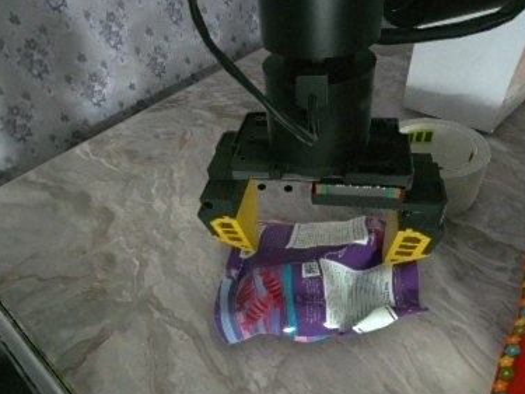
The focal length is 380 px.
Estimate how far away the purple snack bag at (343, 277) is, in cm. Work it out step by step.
Actual size ≈ 14.5 cm
Endpoints: (219, 284), (418, 274)
Size in pixels = √((418 - 219)² + (284 - 274)²) = 199 px
Depth = focal length · actual size / size in pixels = 380 · 14.5 / 199 = 27.7 cm
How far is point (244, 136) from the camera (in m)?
0.24
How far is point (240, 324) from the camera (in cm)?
26.5
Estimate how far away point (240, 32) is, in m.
0.72
